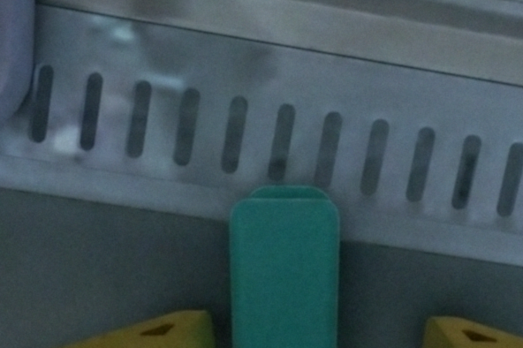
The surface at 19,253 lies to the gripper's left.
